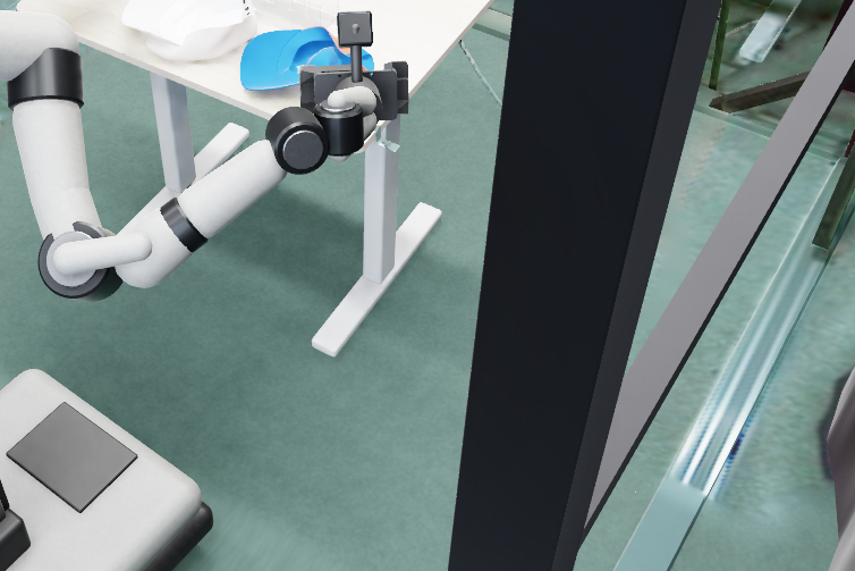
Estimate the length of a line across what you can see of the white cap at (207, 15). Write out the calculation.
True size: about 21.5 cm
Endpoints: (140, 30), (253, 6)
Apparent size = sqrt((253 - 140)^2 + (30 - 6)^2) = 116 px
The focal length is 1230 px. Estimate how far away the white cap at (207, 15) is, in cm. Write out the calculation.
Depth = focal length * true size / apparent size = 1230 * 21.5 / 116 = 228.0 cm
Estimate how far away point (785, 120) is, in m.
1.520
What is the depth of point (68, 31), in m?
1.450
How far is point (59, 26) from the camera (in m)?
1.442
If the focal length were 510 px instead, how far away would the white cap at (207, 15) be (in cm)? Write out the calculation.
Depth = focal length * true size / apparent size = 510 * 21.5 / 116 = 94.5 cm
